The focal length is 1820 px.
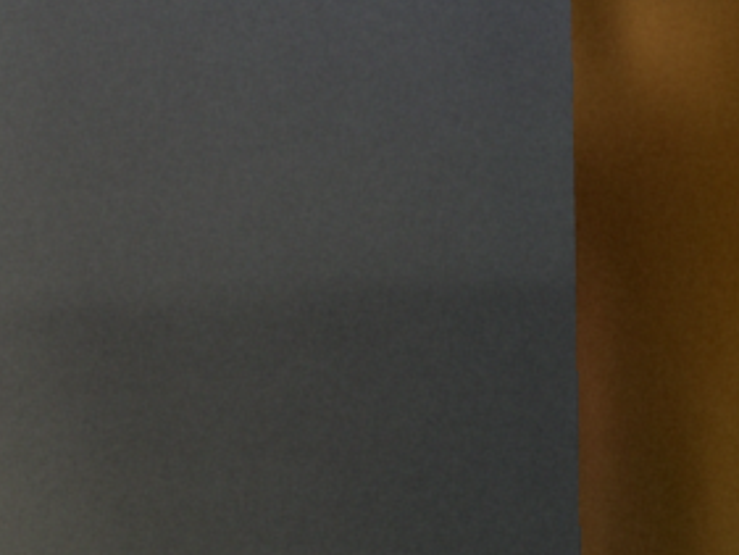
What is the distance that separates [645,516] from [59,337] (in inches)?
5.58

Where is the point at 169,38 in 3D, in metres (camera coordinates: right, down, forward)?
(-0.012, -0.014, 0.107)

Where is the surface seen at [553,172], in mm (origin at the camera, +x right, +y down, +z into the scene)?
(11, -6, 111)

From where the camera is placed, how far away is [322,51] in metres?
0.11

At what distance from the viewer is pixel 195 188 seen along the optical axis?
11.0 cm

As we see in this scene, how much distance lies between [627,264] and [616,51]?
2.7cm

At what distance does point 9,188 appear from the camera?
11.0 centimetres

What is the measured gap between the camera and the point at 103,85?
10.8cm

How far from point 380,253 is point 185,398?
0.01 meters

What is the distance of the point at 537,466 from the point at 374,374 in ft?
0.04

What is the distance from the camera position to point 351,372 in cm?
11.4

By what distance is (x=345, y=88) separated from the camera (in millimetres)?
109

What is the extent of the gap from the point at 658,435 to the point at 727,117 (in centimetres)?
4.9

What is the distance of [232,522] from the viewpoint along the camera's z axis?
116mm

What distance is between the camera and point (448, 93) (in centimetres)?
10.9

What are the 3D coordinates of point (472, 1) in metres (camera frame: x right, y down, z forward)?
(0.006, -0.016, 0.107)

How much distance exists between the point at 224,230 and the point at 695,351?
117mm

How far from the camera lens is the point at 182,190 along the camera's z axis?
110 millimetres
